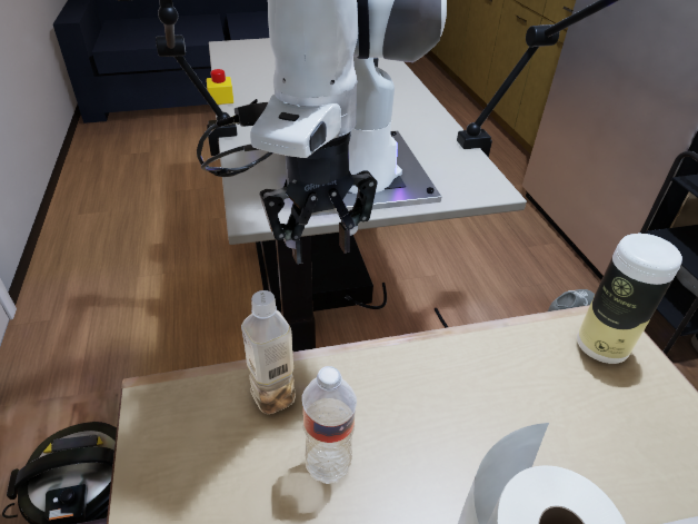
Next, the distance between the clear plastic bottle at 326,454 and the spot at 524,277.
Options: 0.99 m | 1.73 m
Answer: 1.73 m
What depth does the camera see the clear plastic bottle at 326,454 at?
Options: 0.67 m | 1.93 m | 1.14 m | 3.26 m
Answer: 0.67 m
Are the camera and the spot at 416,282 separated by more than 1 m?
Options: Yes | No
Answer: Yes
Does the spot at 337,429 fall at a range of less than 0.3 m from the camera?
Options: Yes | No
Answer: No
